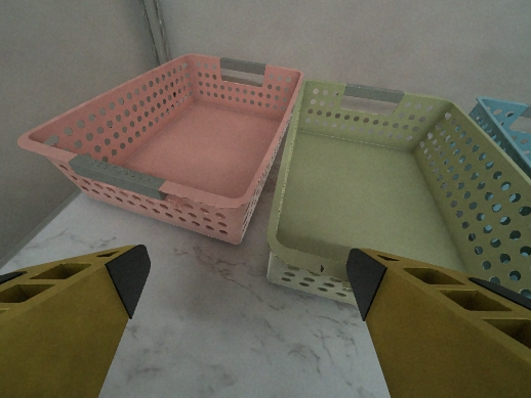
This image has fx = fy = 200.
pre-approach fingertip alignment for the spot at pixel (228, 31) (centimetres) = left: 4.7, then up: 16.6
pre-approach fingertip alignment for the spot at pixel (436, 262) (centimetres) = right: 19.0, then down: 8.9
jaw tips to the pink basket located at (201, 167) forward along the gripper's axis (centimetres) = 19.4
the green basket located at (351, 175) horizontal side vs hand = right
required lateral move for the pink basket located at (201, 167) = left
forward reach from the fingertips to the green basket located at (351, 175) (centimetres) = 19.6
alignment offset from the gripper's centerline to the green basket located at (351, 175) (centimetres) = right: 14.0, then down: 3.9
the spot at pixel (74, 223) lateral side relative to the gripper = left
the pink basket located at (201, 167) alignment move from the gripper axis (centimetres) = left: 7.2, then down: 2.7
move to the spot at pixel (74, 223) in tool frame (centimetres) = left: 19.3, then down: 5.9, then forward: 10.5
